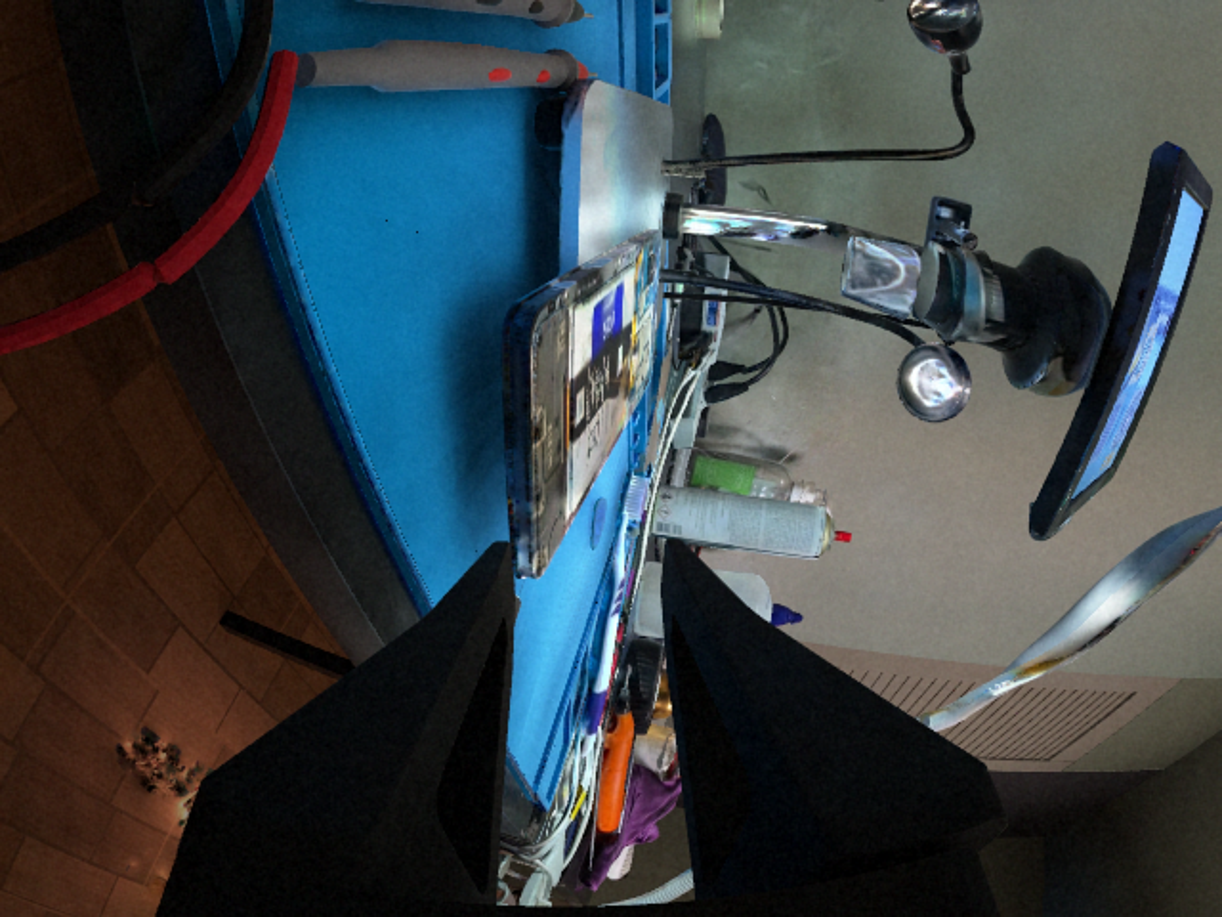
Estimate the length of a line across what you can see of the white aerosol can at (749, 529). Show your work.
Real span ≈ 5.1 cm
Opposite edges: (747, 551), (754, 496)
Apparent span = √((754 - 747)² + (551 - 496)²) = 55 px
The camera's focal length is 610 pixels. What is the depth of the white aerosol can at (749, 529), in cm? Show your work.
Distance from the camera = focal length · real span / apparent span = 610 · 5.1 / 55 = 56.6 cm
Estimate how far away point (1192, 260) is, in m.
0.193
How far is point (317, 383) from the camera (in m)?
0.095
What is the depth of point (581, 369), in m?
0.162
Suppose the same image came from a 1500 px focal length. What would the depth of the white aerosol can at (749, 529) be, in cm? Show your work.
Distance from the camera = focal length · real span / apparent span = 1500 · 5.1 / 55 = 139.1 cm
